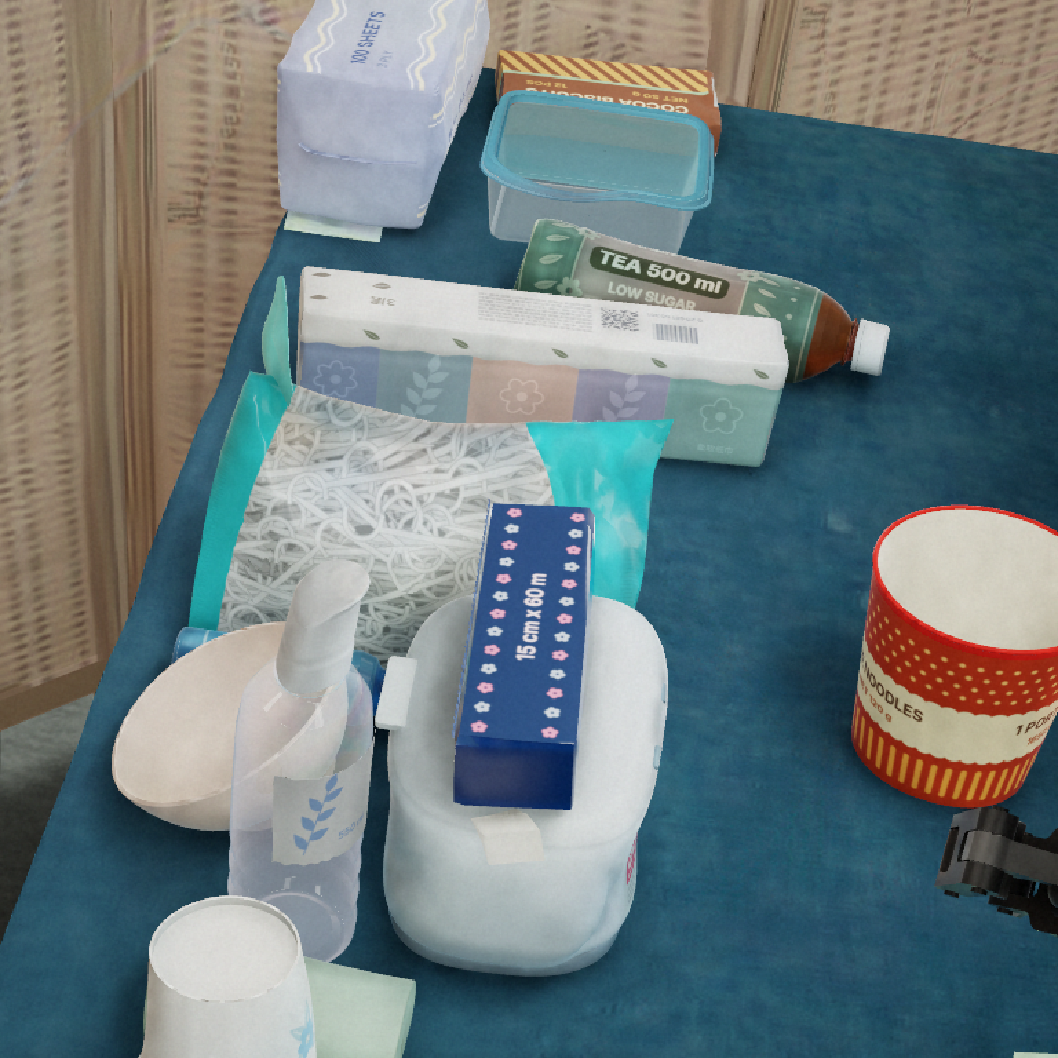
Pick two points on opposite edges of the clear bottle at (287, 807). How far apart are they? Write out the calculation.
Physical span ≈ 5.6 cm
Edge pixels: (231, 802), (366, 815)
Span in pixels = √((366 − 231)² + (815 − 802)²) = 136 px
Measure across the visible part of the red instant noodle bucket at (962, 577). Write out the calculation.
Physical span ≈ 14.6 cm
Edge pixels: (944, 805), (980, 507)
Span in pixels = √((980 − 944)² + (805 − 507)²) = 300 px
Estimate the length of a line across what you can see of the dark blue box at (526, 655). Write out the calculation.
Physical span ≈ 5.0 cm
Edge pixels: (465, 650), (586, 661)
Span in pixels = √((586 − 465)² + (661 − 650)²) = 121 px
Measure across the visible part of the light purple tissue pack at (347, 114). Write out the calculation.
Physical span ≈ 12.4 cm
Edge pixels: (277, 114), (464, 114)
Span in pixels = 464 − 277 = 187 px
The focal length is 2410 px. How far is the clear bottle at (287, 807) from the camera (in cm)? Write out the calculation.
Distance from the camera = focal length × physical span ÷ span in pixels = 2410 × 5.6 ÷ 136 = 99.2 cm
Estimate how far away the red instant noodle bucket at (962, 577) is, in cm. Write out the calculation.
Distance from the camera = focal length × physical span ÷ span in pixels = 2410 × 14.6 ÷ 300 = 117.3 cm
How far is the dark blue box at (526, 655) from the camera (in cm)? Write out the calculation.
Distance from the camera = focal length × physical span ÷ span in pixels = 2410 × 5.0 ÷ 121 = 99.6 cm
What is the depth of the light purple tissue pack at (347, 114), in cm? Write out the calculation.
Distance from the camera = focal length × physical span ÷ span in pixels = 2410 × 12.4 ÷ 187 = 159.8 cm
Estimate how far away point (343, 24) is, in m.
1.536
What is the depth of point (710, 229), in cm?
158.0
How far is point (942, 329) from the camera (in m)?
1.512
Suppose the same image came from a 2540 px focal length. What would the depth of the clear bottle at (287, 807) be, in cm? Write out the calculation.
Distance from the camera = focal length × physical span ÷ span in pixels = 2540 × 5.6 ÷ 136 = 104.6 cm
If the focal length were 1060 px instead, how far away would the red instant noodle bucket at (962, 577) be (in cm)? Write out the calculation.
Distance from the camera = focal length × physical span ÷ span in pixels = 1060 × 14.6 ÷ 300 = 51.6 cm
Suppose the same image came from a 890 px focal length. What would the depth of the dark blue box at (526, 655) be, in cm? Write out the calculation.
Distance from the camera = focal length × physical span ÷ span in pixels = 890 × 5.0 ÷ 121 = 36.8 cm
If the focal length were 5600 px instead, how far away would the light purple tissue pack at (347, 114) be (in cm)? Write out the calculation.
Distance from the camera = focal length × physical span ÷ span in pixels = 5600 × 12.4 ÷ 187 = 371.3 cm
